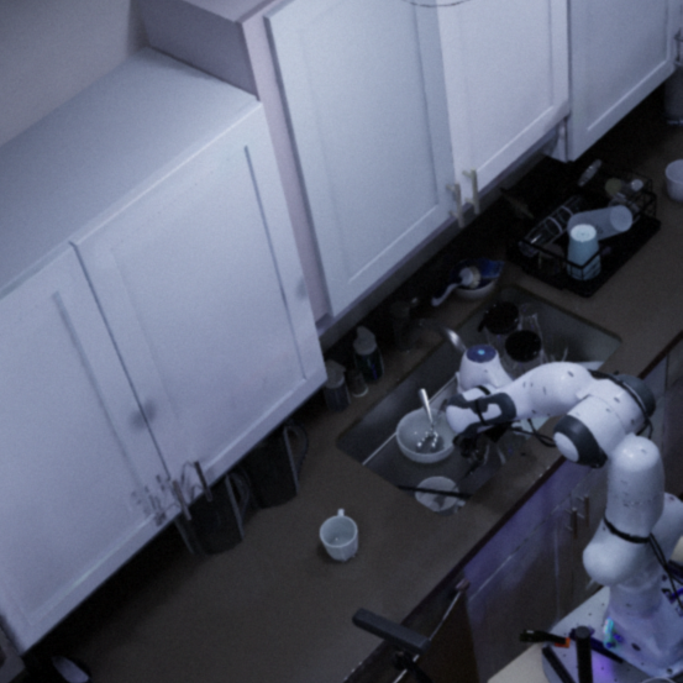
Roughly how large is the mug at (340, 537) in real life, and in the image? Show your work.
Actual size ≈ 10.6 cm
Edges: (330, 517), (350, 557)
Size in the image = √((350 − 330)² + (557 − 517)²) = 45 px
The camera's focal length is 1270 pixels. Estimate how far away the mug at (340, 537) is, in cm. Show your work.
Depth = focal length × actual size / size in the image = 1270 × 10.6 / 45 = 299.2 cm
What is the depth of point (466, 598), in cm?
311.6
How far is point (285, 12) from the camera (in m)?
2.208
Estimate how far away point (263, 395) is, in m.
2.678
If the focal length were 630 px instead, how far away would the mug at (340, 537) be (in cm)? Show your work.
Depth = focal length × actual size / size in the image = 630 × 10.6 / 45 = 148.4 cm
